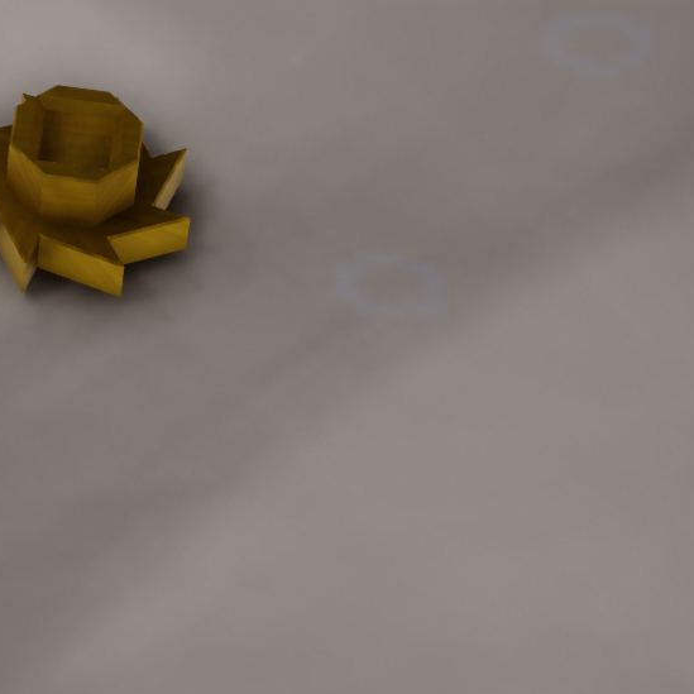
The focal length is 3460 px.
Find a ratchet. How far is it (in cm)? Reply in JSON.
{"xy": [89, 195], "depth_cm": 42.3}
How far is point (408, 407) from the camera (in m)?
0.424
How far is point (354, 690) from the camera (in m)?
0.395
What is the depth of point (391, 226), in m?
0.443
